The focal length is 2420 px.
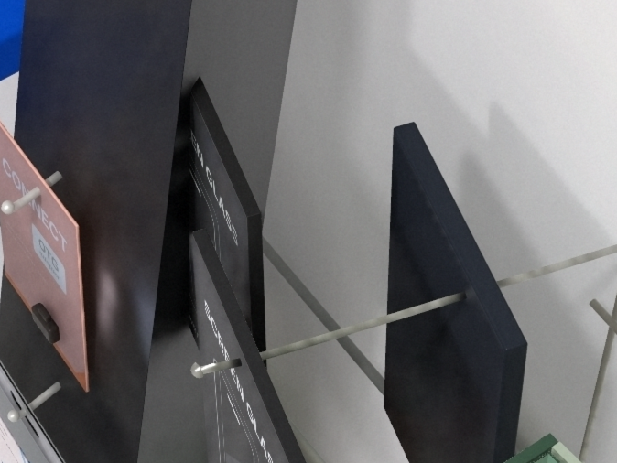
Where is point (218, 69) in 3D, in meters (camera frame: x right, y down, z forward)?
(-0.031, -0.056, 0.836)

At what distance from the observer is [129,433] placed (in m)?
0.973

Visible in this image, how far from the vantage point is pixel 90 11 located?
0.865 metres

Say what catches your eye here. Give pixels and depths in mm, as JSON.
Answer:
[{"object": "pink adapter pack", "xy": [48, 238], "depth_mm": 938}]

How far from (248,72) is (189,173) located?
0.175 feet

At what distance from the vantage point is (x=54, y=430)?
105.9cm

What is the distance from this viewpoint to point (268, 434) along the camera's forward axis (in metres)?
0.759

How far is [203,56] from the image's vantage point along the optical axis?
80.8cm

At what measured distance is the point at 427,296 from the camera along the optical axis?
0.837 m

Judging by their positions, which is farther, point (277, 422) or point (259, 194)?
point (259, 194)

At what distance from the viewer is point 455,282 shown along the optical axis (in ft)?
2.609

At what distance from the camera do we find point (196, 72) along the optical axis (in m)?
0.808

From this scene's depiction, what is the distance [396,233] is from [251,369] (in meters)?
0.113

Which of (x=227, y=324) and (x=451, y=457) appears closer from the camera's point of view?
(x=227, y=324)

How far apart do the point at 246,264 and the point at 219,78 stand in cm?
7.7

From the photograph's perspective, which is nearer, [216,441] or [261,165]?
[216,441]

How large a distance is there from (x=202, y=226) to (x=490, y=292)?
0.133 m

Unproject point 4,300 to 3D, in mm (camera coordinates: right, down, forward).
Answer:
(-135, 31, 1073)
